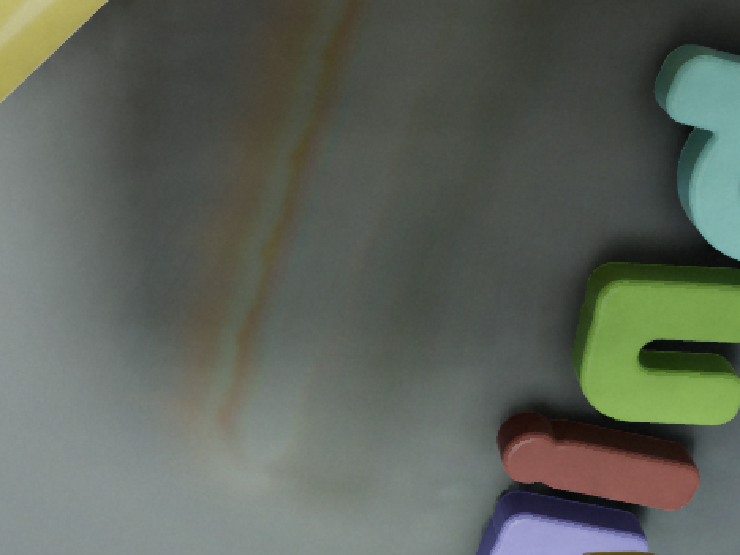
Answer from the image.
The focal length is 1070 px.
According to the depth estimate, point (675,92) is 13.2 cm from the camera.
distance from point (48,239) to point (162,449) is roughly 3.8 cm
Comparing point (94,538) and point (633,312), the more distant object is point (94,538).
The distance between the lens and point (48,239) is 14.3 cm.
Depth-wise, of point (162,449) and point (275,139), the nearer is point (275,139).
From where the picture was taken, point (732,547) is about 17.5 cm away.
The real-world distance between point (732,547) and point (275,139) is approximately 10.0 cm.
